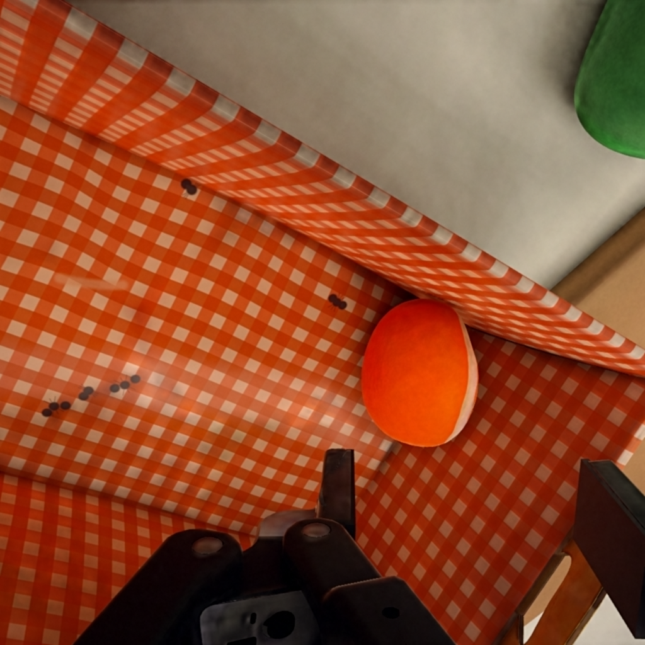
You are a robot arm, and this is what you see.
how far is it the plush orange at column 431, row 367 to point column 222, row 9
about 13.8cm
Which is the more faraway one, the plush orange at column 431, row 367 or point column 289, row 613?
the plush orange at column 431, row 367
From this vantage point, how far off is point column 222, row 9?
about 22.2cm
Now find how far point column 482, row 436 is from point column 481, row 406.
about 1.2cm
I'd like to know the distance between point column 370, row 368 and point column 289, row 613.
about 14.9cm
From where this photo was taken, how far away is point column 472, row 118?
about 26.3cm
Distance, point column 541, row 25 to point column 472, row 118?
about 4.0cm
